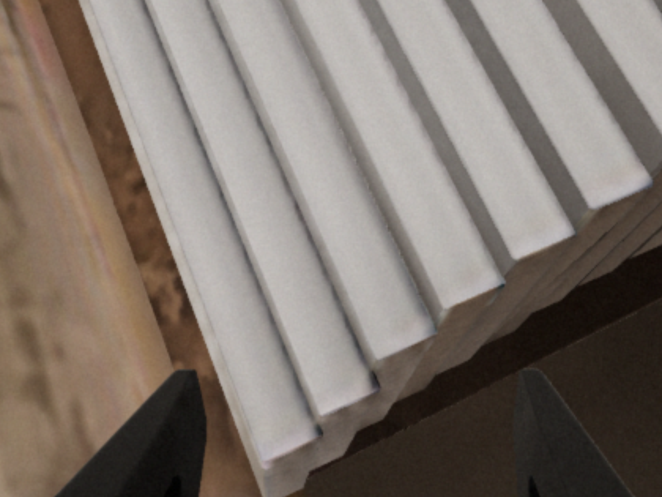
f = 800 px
The spot at pixel [11, 3] lies at roughly 14.4 inches from the camera.
Going straight from the spot at pixel [520, 450] to the spot at pixel [415, 22] covers 3.5 inches.
The spot at pixel [415, 22] has a depth from the camera of 6.5 inches.
Along the camera's viewing axis, the spot at pixel [520, 450] is 4.7 inches out.
The real-world distance between the spot at pixel [464, 286] and the spot at pixel [11, 3] is approximately 11.5 inches.
Comparing the spot at pixel [96, 250] and the spot at pixel [462, 319], the more distant object is the spot at pixel [96, 250].
Looking through the camera, the spot at pixel [464, 286] is about 6.2 inches away.
